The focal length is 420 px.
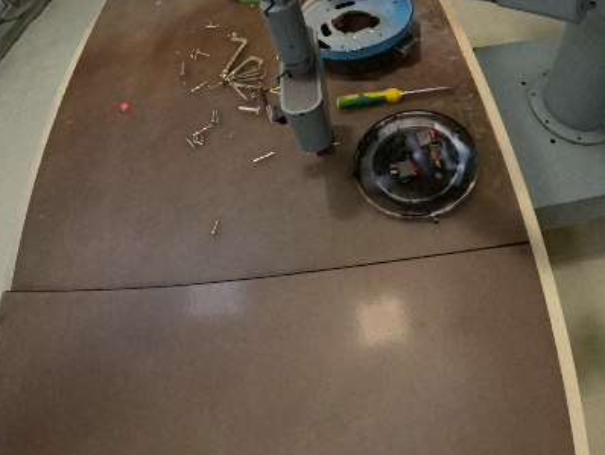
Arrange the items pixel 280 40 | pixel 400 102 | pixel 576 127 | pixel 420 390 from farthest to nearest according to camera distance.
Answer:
pixel 576 127 > pixel 400 102 > pixel 420 390 > pixel 280 40

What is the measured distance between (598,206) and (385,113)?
0.560m

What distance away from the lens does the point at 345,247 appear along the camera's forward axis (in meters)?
0.605

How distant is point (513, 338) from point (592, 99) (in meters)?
0.583

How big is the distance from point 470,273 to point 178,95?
0.676 meters

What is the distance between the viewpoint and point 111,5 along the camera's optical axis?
1.123 meters

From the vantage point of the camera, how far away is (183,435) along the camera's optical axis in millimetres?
541

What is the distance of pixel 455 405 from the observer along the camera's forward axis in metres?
0.469

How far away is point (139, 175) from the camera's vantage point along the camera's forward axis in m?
0.770

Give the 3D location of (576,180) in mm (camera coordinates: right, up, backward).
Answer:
(592, 98, -768)

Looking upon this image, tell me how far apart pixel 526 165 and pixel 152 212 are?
2.522ft

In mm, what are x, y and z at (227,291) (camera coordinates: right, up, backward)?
(-114, -96, -621)

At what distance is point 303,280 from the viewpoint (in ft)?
1.959

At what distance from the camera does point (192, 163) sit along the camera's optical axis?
0.750m

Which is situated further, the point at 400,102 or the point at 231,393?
the point at 400,102

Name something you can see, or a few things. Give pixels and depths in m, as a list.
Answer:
- blue metal housing pan [388,23]: 0.715 m
- shiny round cover [403,200]: 0.604 m

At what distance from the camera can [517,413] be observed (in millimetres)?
442

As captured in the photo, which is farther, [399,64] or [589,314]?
[589,314]
